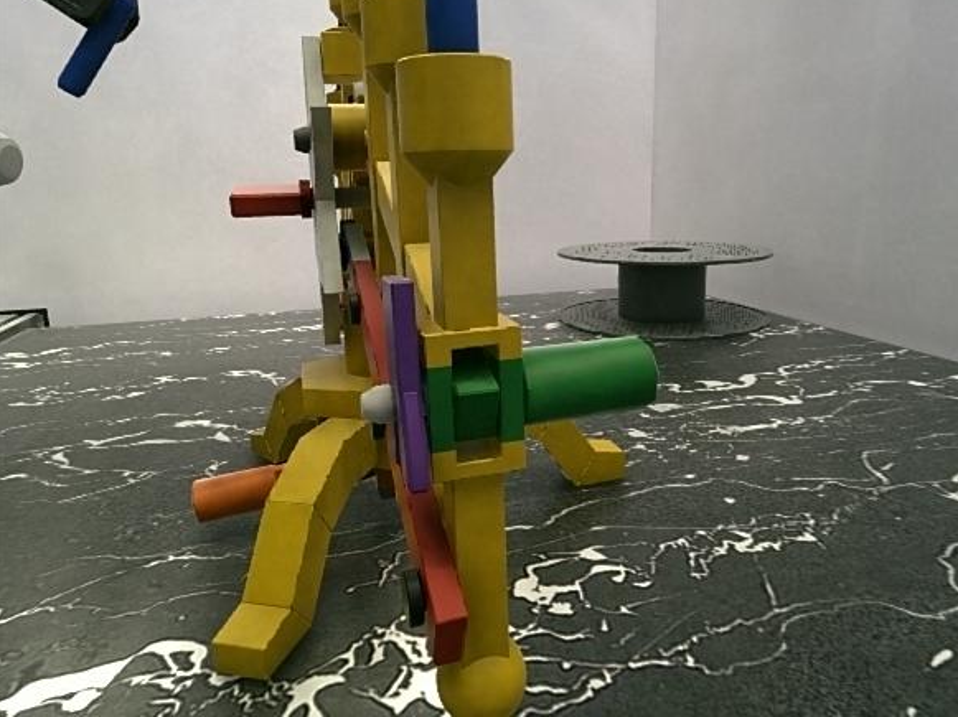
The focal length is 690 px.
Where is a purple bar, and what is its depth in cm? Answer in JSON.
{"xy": [396, 309], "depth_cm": 11.9}
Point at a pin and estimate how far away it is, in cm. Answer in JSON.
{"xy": [609, 378], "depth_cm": 13.2}
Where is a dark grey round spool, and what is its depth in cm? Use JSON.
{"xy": [647, 267], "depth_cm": 62.8}
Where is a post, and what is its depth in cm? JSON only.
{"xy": [436, 106], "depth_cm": 11.2}
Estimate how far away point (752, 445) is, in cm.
34.9
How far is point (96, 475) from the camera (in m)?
0.327
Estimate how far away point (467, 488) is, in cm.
13.0
